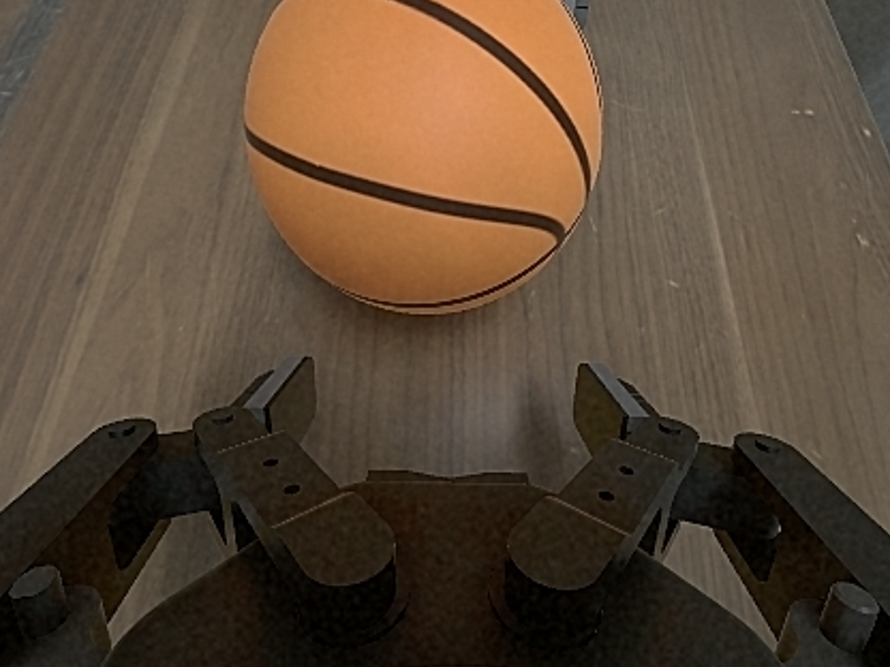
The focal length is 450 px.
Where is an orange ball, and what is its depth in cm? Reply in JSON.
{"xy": [435, 148], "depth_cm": 10.4}
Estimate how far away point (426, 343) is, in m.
0.193
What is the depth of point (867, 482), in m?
0.181
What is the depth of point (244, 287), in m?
0.199
